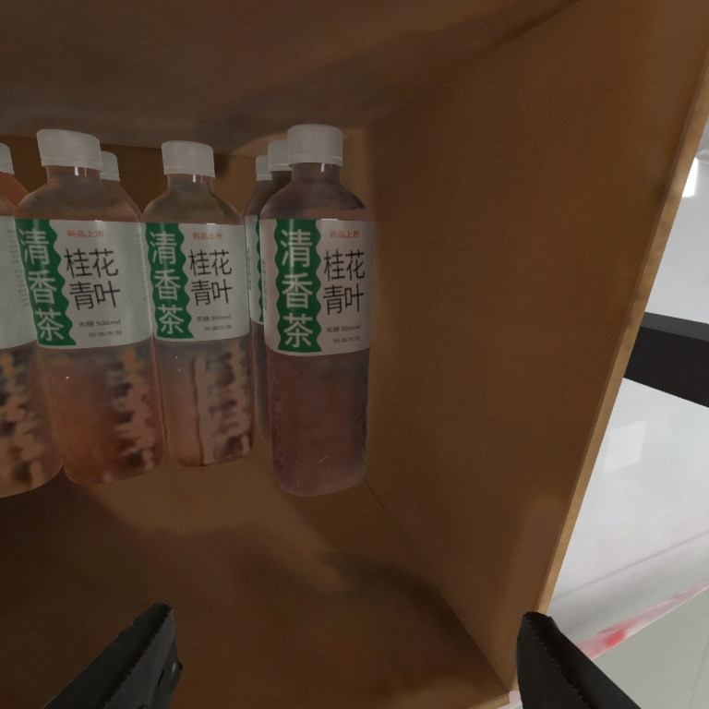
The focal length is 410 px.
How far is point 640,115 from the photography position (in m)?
0.09

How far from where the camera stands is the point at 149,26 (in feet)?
0.40

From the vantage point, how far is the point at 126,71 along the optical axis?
159mm

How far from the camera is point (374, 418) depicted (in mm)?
251

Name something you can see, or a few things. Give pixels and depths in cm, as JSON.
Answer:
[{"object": "long pale strip", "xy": [606, 642], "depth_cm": 68.6}, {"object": "tea bottle", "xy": [104, 441], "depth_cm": 24.8}]

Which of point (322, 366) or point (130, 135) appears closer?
point (322, 366)

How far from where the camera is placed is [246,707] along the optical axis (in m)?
0.15

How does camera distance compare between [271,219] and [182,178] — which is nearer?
[271,219]

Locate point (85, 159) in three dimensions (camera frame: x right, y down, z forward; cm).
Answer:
(-14.5, -10.5, 22.1)

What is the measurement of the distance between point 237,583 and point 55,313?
0.17 meters

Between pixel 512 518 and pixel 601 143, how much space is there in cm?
11.4

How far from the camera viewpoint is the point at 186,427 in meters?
0.26

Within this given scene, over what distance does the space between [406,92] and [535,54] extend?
68mm

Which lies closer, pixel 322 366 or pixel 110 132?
pixel 322 366

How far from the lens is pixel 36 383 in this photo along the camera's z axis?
9.46 inches

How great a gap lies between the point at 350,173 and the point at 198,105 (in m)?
0.09

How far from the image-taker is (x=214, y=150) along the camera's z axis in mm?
314

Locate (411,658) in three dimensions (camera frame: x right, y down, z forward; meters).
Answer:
(0.023, 0.122, 0.164)
